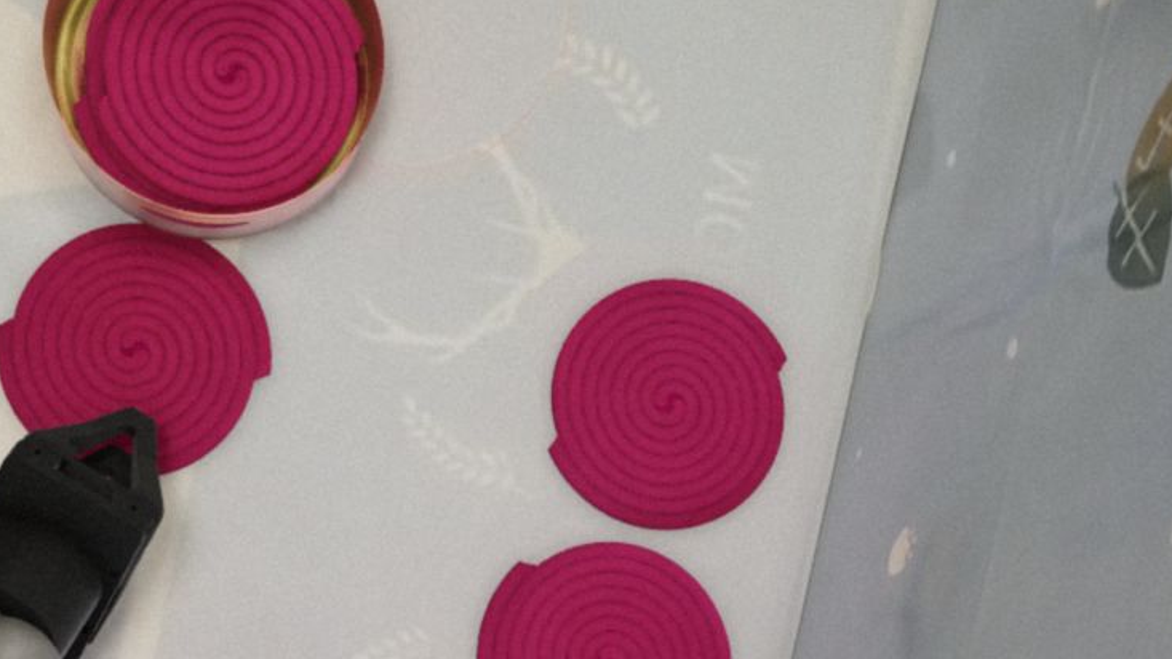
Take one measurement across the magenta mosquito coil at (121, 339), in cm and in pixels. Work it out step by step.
Physical size ≈ 11.9 cm
Endpoints: (30, 279), (239, 418)
Apparent size = √((239 − 30)² + (418 − 279)²) = 251 px
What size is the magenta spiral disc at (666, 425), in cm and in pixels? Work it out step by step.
Physical size ≈ 12.7 cm
Endpoints: (659, 531), (676, 278)
Apparent size = √((676 − 659)² + (531 − 278)²) = 254 px
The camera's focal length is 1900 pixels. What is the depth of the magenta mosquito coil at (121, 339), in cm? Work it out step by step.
Distance = focal length × physical size ÷ apparent size = 1900 × 11.9 ÷ 251 = 90.1 cm
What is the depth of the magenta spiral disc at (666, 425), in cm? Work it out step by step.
Distance = focal length × physical size ÷ apparent size = 1900 × 12.7 ÷ 254 = 95.0 cm
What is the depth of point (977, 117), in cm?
87.7
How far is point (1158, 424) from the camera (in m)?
0.630
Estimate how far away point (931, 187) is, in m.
0.916
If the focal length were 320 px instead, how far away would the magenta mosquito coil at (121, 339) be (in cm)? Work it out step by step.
Distance = focal length × physical size ÷ apparent size = 320 × 11.9 ÷ 251 = 15.2 cm
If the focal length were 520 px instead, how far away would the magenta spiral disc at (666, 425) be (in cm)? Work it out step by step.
Distance = focal length × physical size ÷ apparent size = 520 × 12.7 ÷ 254 = 26.0 cm
